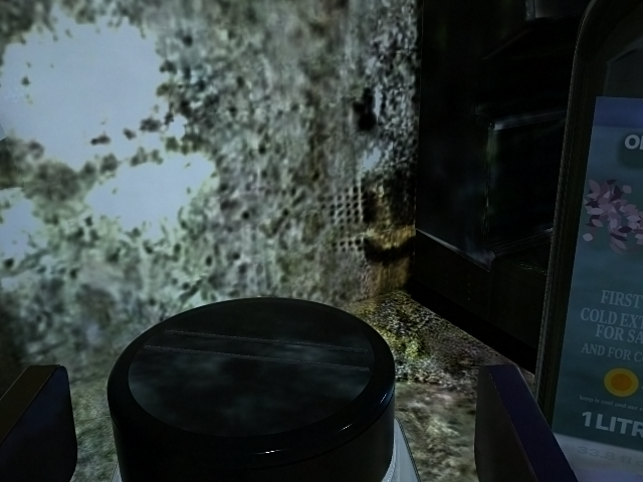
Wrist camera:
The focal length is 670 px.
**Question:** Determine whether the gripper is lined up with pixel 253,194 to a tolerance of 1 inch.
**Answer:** No.

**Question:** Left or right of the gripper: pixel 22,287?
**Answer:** Left.

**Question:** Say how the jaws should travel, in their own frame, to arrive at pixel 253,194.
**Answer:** 1.4 inches left, 1.4 inches down, 12.0 inches forward.

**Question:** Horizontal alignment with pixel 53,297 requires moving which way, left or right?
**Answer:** Left.

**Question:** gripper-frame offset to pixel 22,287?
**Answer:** 6.2 inches left, 2.8 inches down, 9.1 inches forward.

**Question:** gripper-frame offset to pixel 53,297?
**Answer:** 5.7 inches left, 3.2 inches down, 9.5 inches forward.

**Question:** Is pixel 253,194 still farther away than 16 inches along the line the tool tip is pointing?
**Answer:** No.

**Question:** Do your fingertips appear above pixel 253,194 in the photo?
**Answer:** No.

